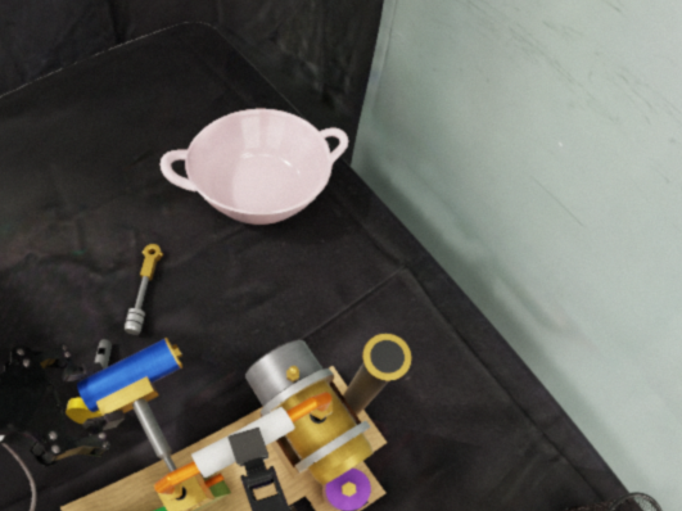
### Calculate the distance from the pipe at x=224, y=455 to the boiler at x=289, y=360. I need it in centimetres.
11.2cm

### Estimate the camera's range to the point at x=299, y=122. I need it in centimetres.
57.3cm

### Depth reading at the piston at x=135, y=322 in centimetres?
45.6cm

### What depth does the camera see the point at x=167, y=315 at in centimetres?
48.5cm

